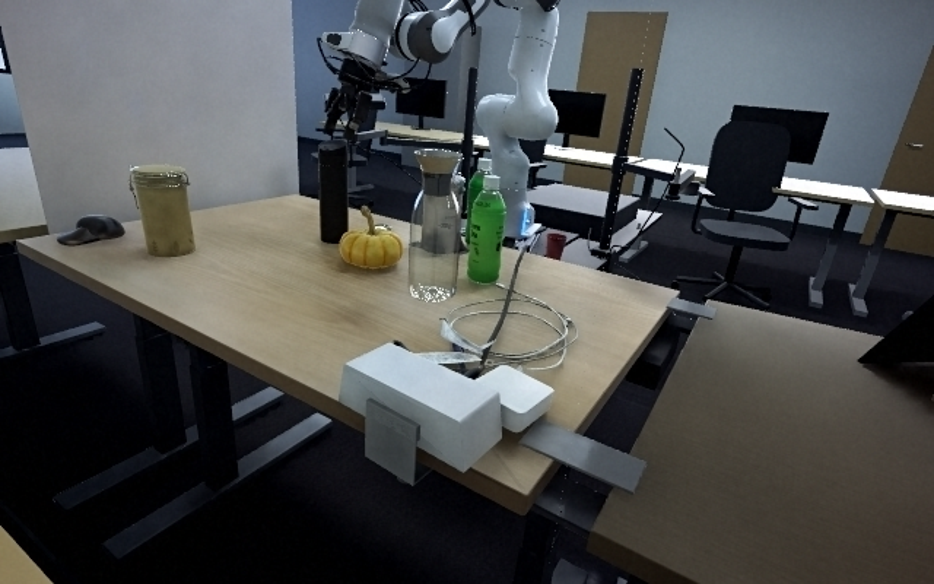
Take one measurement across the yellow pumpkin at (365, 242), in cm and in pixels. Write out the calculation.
Actual span ~ 10.7 cm
Opposite edges: (352, 230), (390, 265)
Span in the image = sqrt((390 - 352)**2 + (265 - 230)**2) = 52 px
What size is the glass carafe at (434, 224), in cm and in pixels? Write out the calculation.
Actual span ~ 24.1 cm
Opposite edges: (433, 302), (436, 160)
Span in the image = sqrt((436 - 433)**2 + (302 - 160)**2) = 142 px
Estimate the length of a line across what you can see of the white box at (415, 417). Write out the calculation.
Actual span ~ 13.0 cm
Opposite edges: (391, 472), (439, 365)
Span in the image = sqrt((439 - 391)**2 + (472 - 365)**2) = 117 px
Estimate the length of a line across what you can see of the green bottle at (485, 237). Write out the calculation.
Actual span ~ 18.9 cm
Opposite edges: (481, 284), (491, 187)
Span in the image = sqrt((491 - 481)**2 + (284 - 187)**2) = 98 px
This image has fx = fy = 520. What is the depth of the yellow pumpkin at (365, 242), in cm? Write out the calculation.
Distance = focal length * actual span / span in the image = 520 * 10.7 / 52 = 107.0 cm
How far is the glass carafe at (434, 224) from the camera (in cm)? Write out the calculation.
Distance = focal length * actual span / span in the image = 520 * 24.1 / 142 = 88.3 cm
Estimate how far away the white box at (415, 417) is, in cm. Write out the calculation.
Distance = focal length * actual span / span in the image = 520 * 13.0 / 117 = 57.8 cm
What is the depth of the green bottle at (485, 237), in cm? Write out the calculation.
Distance = focal length * actual span / span in the image = 520 * 18.9 / 98 = 100.3 cm
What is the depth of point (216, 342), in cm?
73.3
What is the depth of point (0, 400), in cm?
185.5
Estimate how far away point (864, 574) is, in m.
0.45
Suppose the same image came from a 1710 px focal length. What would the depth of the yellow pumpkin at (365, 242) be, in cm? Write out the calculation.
Distance = focal length * actual span / span in the image = 1710 * 10.7 / 52 = 351.9 cm
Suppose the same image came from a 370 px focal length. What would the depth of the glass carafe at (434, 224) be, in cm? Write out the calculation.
Distance = focal length * actual span / span in the image = 370 * 24.1 / 142 = 62.8 cm
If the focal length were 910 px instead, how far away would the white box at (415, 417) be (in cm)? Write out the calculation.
Distance = focal length * actual span / span in the image = 910 * 13.0 / 117 = 101.1 cm
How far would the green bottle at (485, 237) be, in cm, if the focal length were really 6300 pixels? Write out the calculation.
Distance = focal length * actual span / span in the image = 6300 * 18.9 / 98 = 1215.0 cm
